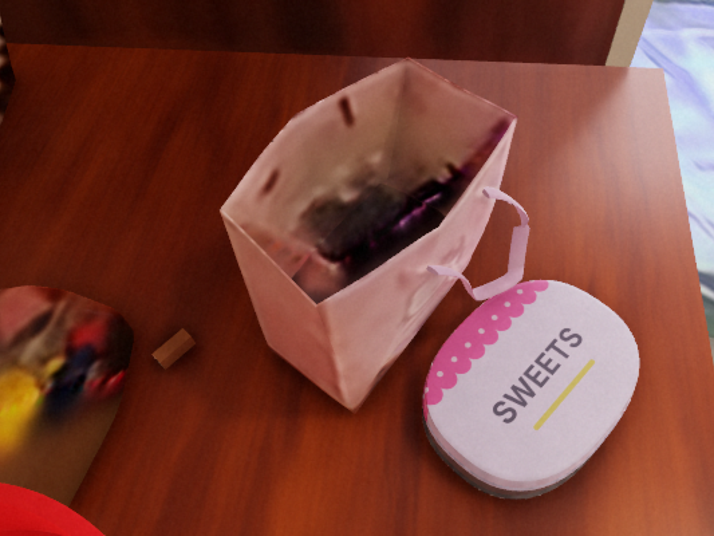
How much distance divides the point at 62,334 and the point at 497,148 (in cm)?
24.0

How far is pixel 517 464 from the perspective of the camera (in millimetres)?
285

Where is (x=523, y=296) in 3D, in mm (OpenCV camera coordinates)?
(88, 15, 333)

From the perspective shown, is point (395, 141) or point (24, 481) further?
point (395, 141)

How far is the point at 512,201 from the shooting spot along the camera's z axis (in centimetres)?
28.4

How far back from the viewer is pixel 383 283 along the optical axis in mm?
242

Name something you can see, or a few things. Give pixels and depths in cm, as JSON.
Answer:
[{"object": "pink paper gift bag", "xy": [366, 319], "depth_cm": 25.7}, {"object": "small brown block", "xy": [169, 358], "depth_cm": 35.2}]

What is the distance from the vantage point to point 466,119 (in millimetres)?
289

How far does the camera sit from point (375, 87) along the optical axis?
0.292 m

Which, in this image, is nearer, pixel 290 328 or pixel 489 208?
pixel 290 328

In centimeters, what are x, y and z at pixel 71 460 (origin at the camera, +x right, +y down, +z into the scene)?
(-14.1, 9.5, 31.1)

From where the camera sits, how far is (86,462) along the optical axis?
32.3 cm

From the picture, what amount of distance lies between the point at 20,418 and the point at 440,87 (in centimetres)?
24.7

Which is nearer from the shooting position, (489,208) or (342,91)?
(342,91)

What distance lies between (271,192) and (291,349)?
8.2 centimetres

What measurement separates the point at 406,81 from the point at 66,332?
0.719 feet

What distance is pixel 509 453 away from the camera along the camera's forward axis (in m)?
0.287

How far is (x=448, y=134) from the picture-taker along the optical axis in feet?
1.003
